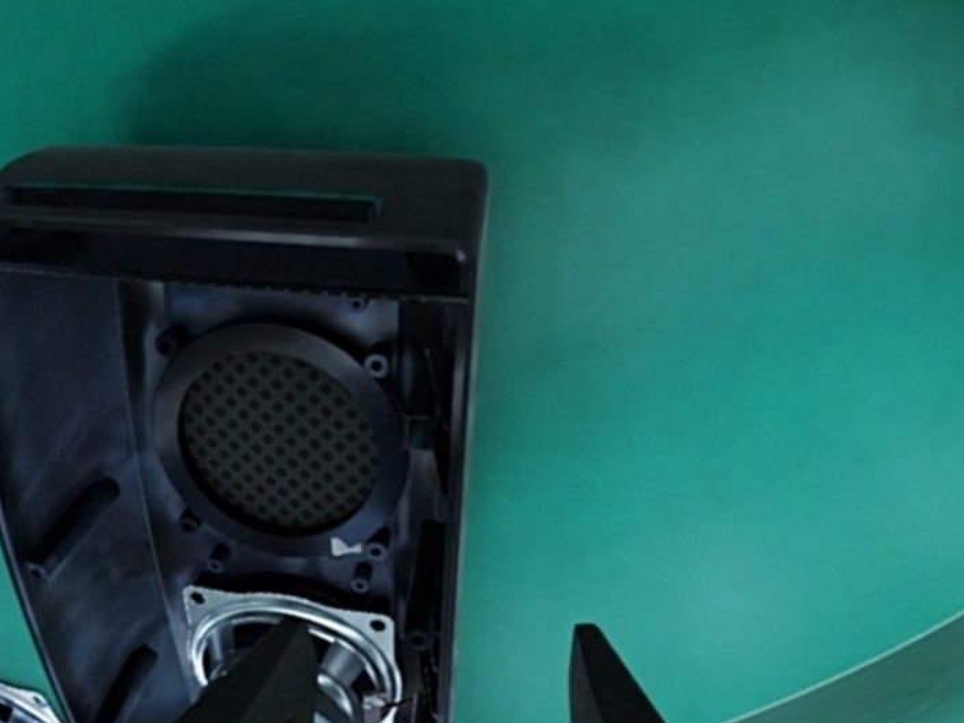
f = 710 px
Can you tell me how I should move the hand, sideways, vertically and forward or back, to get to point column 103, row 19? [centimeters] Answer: 9.0 cm left, 9.2 cm up and 9.5 cm forward
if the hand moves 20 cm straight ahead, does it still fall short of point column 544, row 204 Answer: No
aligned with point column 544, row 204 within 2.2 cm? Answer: No
